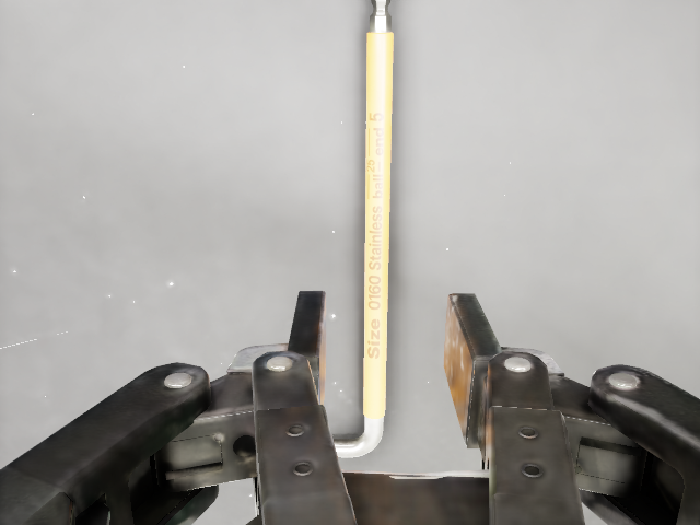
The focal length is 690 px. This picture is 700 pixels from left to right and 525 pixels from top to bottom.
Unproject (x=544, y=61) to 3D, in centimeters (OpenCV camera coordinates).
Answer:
(5.9, -6.1, 20.8)

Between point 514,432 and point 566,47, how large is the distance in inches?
5.63

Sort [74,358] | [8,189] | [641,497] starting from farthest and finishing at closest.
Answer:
[74,358] > [8,189] > [641,497]

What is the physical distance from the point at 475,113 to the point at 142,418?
0.143 meters

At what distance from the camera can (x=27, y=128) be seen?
0.215 metres

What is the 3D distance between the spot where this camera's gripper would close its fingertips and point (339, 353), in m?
0.067

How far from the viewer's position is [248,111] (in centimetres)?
21.3

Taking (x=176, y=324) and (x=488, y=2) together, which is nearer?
(x=488, y=2)

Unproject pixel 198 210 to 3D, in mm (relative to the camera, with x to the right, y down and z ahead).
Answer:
(-50, -17, 224)

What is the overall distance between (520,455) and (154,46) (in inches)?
6.50

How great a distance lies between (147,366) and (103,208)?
5.9cm

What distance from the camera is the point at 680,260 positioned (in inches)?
9.05

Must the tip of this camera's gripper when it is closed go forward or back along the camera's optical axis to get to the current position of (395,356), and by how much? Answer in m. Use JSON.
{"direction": "forward", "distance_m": 0.064}

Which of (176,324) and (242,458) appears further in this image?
(176,324)

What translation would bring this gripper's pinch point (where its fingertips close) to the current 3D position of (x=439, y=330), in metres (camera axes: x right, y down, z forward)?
(0.022, 0.007, 0.061)

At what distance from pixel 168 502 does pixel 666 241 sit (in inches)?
7.07

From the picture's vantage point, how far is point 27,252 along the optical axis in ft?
0.752

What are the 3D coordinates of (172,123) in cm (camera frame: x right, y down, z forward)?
(-5.6, -4.4, 21.4)

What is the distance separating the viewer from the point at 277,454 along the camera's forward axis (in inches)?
3.84

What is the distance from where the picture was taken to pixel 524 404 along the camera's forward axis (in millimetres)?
119

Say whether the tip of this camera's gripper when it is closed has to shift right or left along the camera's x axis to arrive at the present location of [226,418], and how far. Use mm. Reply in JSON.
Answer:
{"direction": "left", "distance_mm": 32}

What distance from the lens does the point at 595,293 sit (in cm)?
23.4

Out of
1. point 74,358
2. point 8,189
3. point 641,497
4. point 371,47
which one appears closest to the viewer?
point 641,497

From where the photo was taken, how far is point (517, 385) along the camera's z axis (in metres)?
0.125

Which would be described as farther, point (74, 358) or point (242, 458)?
point (74, 358)

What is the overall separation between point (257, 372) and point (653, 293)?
0.161 m

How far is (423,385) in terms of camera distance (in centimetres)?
24.6
